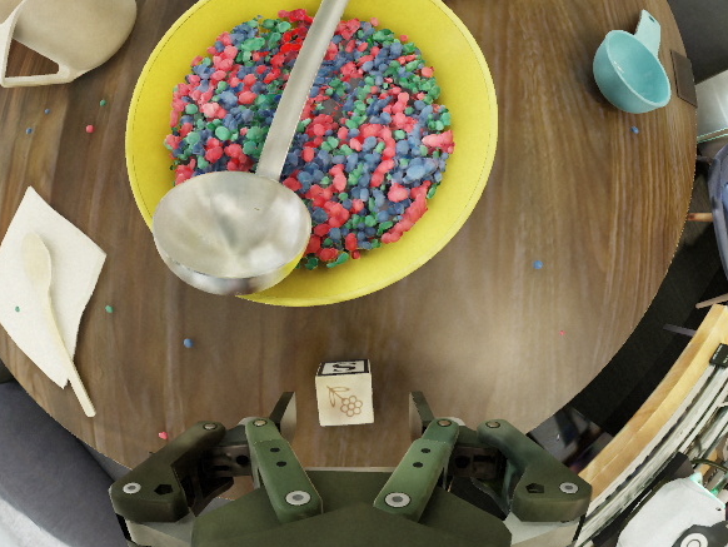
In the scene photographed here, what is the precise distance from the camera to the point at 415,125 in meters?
0.179

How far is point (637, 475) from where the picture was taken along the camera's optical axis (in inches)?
13.76

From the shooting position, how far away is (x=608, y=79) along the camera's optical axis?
0.605 feet

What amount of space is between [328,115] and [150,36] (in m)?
0.171

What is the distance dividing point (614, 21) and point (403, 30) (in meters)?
0.205

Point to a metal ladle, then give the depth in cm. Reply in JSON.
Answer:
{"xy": [200, 234], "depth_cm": 16.2}

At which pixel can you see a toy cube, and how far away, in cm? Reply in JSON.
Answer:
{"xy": [339, 392], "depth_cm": 19.1}

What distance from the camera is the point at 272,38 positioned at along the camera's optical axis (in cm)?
17.5

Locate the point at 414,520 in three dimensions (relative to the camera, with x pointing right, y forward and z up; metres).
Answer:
(0.013, 0.077, -0.060)

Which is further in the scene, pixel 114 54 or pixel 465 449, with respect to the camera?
pixel 114 54

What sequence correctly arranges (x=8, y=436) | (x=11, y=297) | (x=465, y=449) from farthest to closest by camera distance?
1. (x=8, y=436)
2. (x=11, y=297)
3. (x=465, y=449)

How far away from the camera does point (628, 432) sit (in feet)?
1.274

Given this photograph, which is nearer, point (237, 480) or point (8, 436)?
point (237, 480)

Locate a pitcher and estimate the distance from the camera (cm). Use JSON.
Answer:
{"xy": [53, 24], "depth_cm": 13.8}

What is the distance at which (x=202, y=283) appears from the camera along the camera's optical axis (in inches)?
4.82

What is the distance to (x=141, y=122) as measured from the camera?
0.154 metres

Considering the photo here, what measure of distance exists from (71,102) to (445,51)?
0.277 m

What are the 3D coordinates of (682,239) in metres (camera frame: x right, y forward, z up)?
(1.437, 1.254, 0.160)

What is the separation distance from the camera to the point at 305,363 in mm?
221

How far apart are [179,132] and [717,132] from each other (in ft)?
6.544
